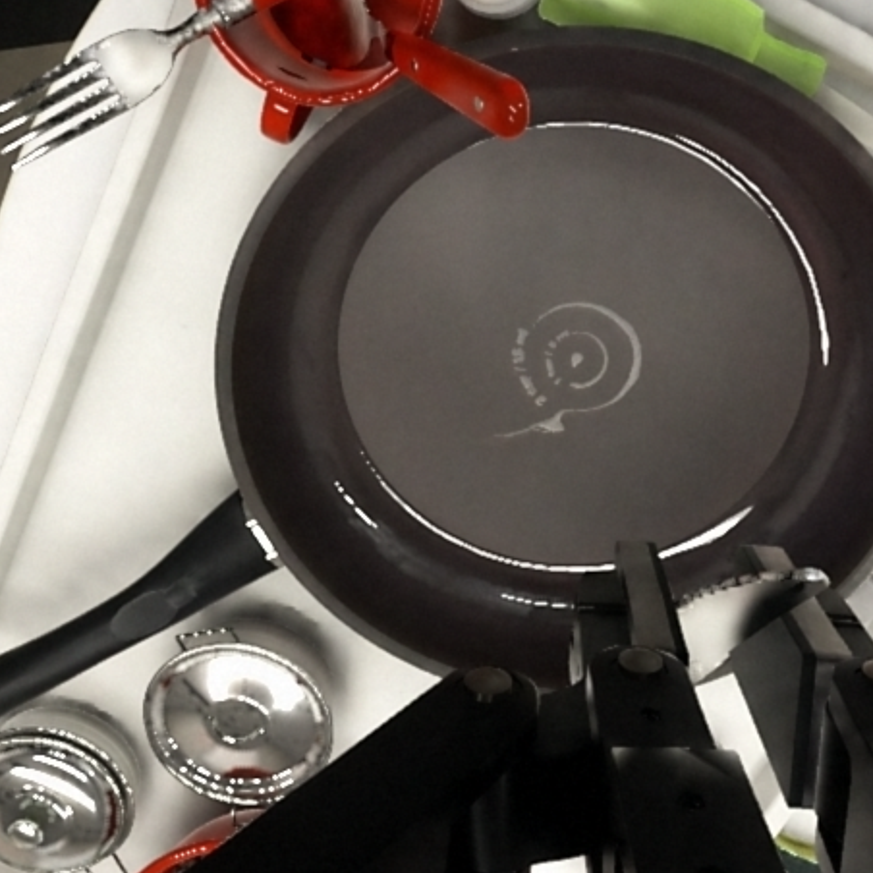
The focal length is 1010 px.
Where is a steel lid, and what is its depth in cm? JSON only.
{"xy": [265, 698], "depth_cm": 51.2}
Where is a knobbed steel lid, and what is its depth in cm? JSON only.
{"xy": [14, 787], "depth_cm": 54.0}
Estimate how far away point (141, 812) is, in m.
0.590
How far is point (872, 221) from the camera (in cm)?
41.7
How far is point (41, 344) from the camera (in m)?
0.506
